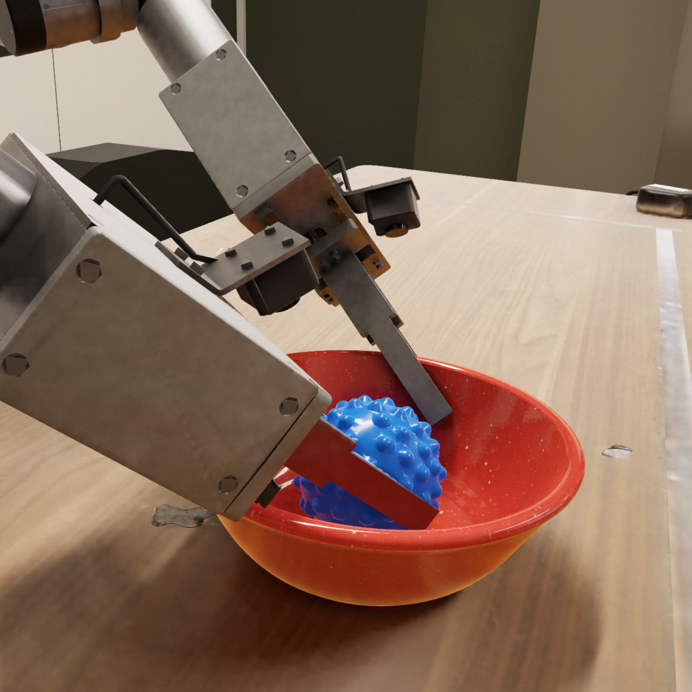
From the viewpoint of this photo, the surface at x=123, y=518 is 13.9 inches away.
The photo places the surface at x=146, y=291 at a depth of 7.2 inches.
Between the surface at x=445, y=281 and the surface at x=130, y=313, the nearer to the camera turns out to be the surface at x=130, y=313.
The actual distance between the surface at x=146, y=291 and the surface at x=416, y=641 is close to 6.9 inches.
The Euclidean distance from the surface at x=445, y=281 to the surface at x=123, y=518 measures 16.8 inches.
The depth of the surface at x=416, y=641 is 11.5 inches.
